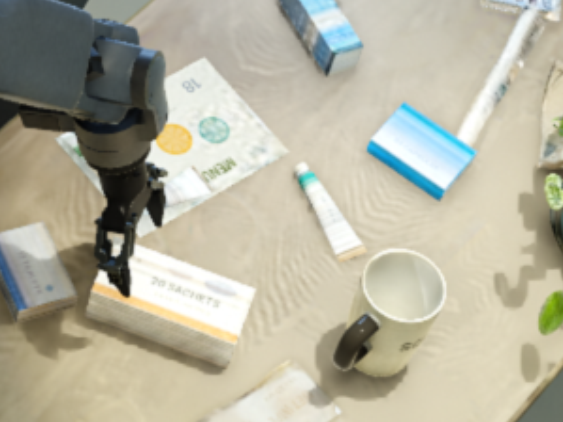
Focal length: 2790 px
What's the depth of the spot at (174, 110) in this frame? 313 cm
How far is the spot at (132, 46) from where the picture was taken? 267 cm
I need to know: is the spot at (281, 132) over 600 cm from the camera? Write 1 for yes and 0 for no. 0
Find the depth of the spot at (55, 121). 275 cm
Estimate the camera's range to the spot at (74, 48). 258 cm
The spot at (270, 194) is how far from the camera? 310 cm
